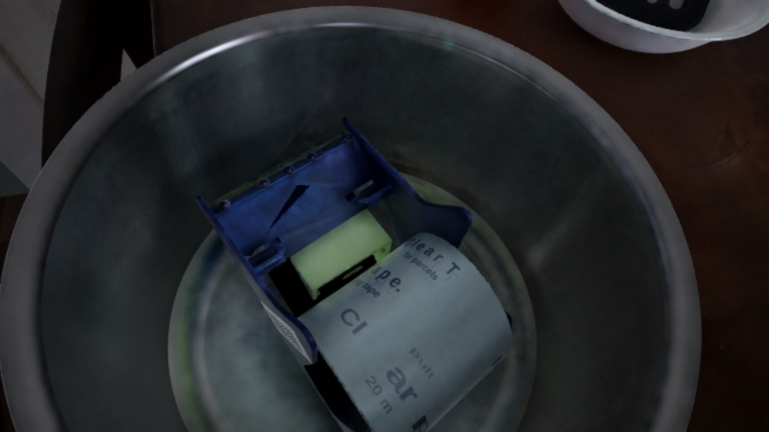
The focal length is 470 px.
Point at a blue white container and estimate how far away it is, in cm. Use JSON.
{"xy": [376, 359], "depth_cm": 12.1}
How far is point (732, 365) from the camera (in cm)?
18.6
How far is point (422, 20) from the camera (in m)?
0.15
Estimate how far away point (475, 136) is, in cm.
17.0
